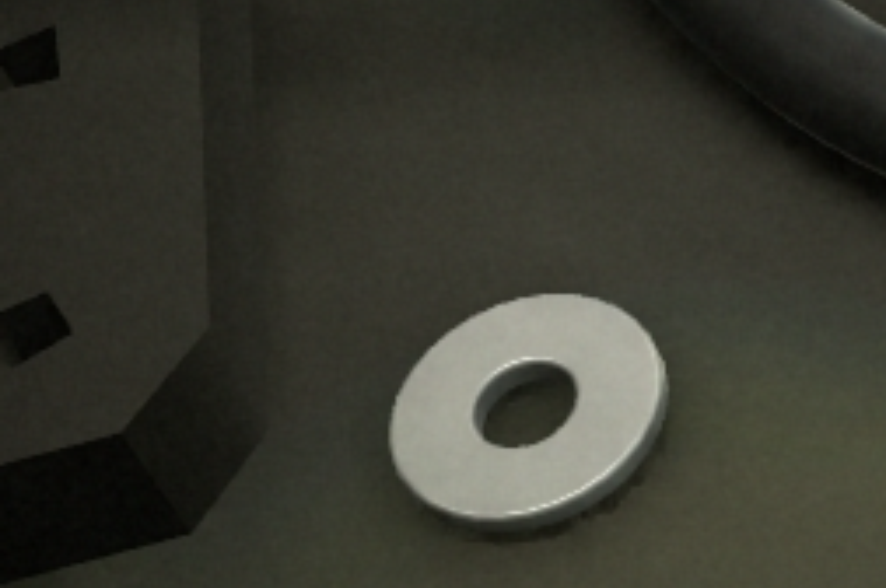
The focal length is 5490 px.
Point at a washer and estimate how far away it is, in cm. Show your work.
Location: (446, 435)
Edge pixels: (399, 478), (656, 350)
Size in the image = √((656 - 399)² + (478 - 350)²) = 287 px
Real size ≈ 1.9 cm
Distance = focal length × real size / size in the image = 5490 × 1.9 / 287 = 36.3 cm
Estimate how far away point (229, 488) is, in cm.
36.9
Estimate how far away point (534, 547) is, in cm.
35.9
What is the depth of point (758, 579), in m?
0.35
